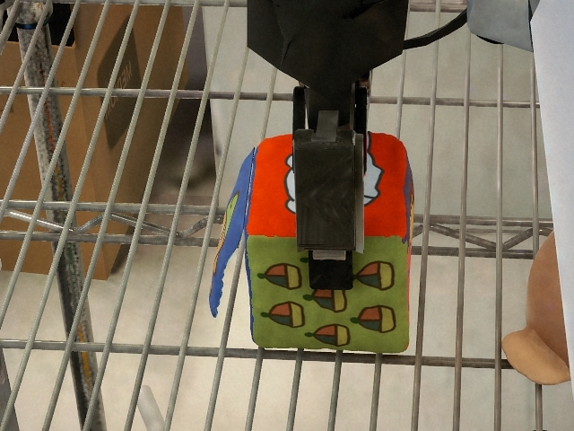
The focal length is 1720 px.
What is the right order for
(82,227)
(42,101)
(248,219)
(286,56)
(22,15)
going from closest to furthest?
(286,56) < (248,219) < (82,227) < (42,101) < (22,15)

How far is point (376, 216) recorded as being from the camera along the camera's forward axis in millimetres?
830

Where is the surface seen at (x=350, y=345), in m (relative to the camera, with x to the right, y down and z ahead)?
(0.032, 0.065, 0.866)

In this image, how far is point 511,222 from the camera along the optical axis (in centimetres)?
95.5

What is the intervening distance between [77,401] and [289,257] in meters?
0.643

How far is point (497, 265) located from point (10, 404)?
0.268 m

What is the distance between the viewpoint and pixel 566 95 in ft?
0.400

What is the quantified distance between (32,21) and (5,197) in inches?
9.47

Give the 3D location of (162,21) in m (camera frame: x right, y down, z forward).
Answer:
(-0.081, -0.127, 1.123)

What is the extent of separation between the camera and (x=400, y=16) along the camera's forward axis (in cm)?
78.2

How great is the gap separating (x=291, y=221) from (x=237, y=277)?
99 mm

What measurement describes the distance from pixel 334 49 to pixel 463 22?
0.137m

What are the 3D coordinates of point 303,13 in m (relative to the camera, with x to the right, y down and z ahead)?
(0.007, -0.089, 0.757)

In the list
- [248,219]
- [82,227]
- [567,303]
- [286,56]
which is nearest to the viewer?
[567,303]

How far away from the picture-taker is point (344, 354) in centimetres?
87.7

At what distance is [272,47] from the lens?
0.783m

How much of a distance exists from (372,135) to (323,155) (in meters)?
0.121

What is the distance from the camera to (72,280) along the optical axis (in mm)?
1346

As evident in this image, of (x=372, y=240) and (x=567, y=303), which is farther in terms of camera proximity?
(x=372, y=240)

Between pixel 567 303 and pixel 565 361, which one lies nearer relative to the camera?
pixel 567 303

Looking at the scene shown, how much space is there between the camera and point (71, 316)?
1370 millimetres

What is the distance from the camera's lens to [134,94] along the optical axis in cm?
107.0

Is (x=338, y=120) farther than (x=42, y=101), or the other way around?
(x=42, y=101)
